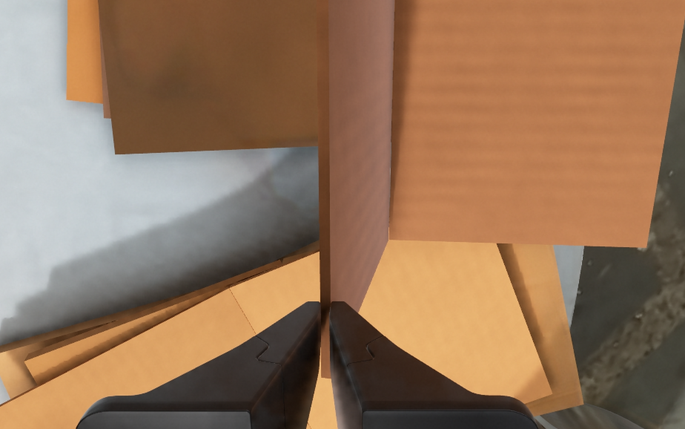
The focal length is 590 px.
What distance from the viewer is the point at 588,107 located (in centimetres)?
25.7

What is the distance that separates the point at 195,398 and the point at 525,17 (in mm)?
216

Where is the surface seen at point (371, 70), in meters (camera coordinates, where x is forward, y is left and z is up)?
(0.205, -0.010, 0.050)

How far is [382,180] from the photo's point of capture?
24.9cm

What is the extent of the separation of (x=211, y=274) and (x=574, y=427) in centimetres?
29.2

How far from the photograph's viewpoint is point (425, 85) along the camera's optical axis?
26.1 centimetres

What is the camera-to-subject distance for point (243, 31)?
1.055 feet

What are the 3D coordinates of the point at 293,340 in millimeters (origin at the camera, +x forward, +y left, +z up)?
(128, 11, -27)

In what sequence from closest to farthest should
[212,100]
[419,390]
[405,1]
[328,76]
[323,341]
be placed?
[419,390]
[328,76]
[323,341]
[405,1]
[212,100]

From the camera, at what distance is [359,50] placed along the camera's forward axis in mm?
182

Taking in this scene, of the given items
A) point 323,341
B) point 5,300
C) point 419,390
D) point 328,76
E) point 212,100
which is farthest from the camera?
point 5,300

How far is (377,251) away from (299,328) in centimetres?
11.6

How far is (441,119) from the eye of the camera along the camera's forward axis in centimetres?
26.5

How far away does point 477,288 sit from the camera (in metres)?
0.351

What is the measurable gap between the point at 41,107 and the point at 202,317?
14.8 cm

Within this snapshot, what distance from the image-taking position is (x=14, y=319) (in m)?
0.356

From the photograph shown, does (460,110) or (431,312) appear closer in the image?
(460,110)

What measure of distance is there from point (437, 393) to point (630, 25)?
212 millimetres

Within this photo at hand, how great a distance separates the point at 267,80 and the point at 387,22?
0.114 meters

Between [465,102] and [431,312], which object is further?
[431,312]

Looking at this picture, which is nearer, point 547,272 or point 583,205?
point 583,205

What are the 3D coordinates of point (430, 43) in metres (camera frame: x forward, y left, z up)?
(0.255, -0.038, 0.074)

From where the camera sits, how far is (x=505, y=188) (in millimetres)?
271
